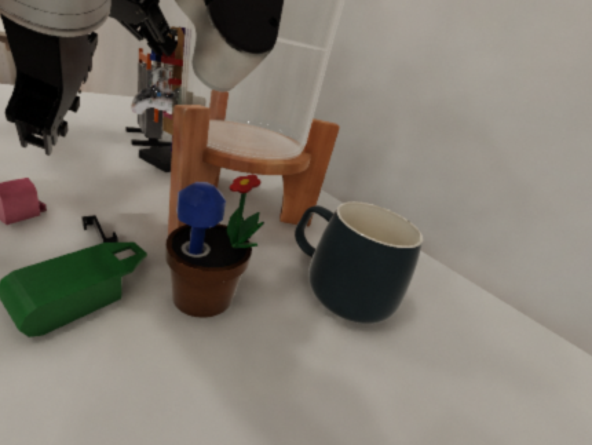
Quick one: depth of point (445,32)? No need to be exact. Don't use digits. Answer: Thirty-nine centimetres
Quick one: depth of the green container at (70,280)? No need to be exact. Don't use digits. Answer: Twenty-one centimetres
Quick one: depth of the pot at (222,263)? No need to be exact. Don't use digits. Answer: Twenty-three centimetres
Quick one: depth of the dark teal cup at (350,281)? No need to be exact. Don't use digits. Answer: Twenty-six centimetres
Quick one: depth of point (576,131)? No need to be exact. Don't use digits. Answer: Thirty-three centimetres
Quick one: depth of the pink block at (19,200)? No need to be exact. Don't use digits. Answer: Twenty-seven centimetres
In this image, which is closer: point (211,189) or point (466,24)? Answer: Point (211,189)
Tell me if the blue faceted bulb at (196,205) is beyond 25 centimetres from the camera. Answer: No
